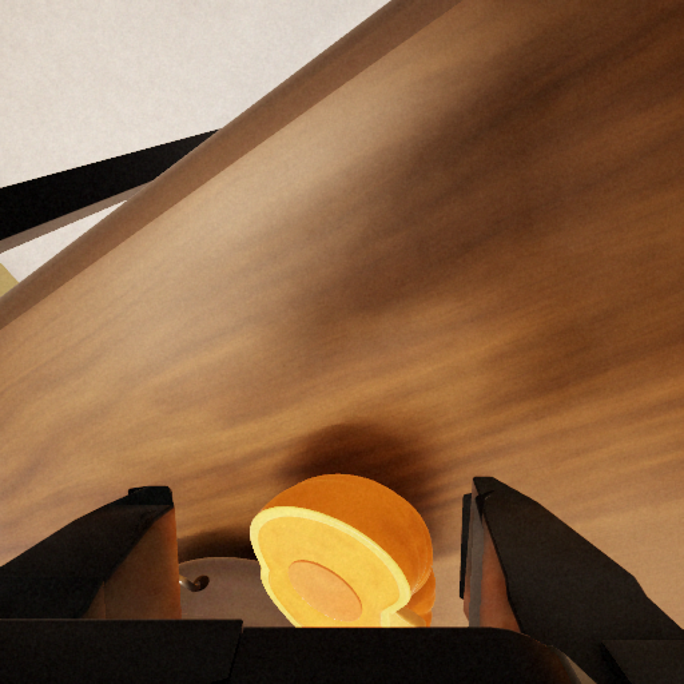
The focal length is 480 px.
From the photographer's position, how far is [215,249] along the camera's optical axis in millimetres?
108

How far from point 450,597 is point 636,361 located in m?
0.098

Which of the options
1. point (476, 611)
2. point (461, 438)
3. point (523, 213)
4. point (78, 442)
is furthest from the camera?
point (78, 442)

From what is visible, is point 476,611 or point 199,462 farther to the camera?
point 199,462

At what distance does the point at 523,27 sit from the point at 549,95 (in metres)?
0.012

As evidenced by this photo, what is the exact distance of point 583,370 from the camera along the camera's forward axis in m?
0.108

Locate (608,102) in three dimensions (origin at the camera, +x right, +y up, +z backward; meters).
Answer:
(0.046, 0.041, -0.083)

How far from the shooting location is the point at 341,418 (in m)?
0.126

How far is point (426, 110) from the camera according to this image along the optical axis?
88 millimetres

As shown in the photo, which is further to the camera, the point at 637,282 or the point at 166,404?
the point at 166,404

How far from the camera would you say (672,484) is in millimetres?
119

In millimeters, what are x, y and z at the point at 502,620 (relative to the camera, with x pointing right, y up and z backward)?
(19, -33, -56)

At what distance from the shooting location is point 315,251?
104 mm

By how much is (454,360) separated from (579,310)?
0.093 ft

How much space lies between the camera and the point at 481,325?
10.7cm

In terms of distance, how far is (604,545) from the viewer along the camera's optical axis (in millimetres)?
133
